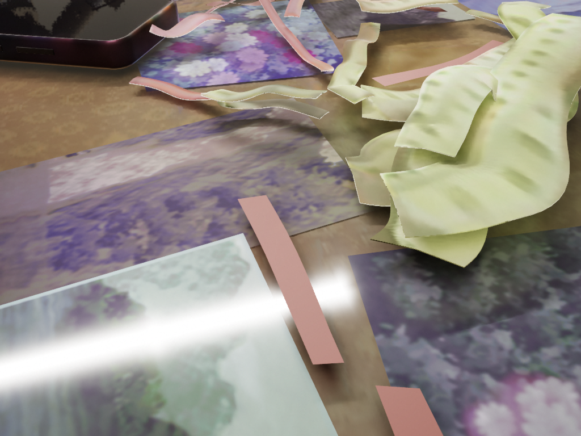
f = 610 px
I need to know which is nearer the camera, the pink strip at pixel <158, 86> or pixel <548, 138>.
Pixel <548, 138>
Depth-wise, pixel <299, 13> or pixel <276, 246>: which comes first?
Pixel <276, 246>
Estimate how far from the lens the yellow strip at pixel <440, 197> is. Round it.
Approx. 20 cm
Compare the depth of pixel <328, 332> and pixel <436, 77>; which is closer to the camera?
Pixel <328, 332>
Who is nearer to the camera, pixel <523, 101> or pixel <172, 12>?
Pixel <523, 101>
How far does the yellow strip at pixel <440, 197> sit from the pink strip at pixel <158, 86>? Round it.
Approx. 18 cm
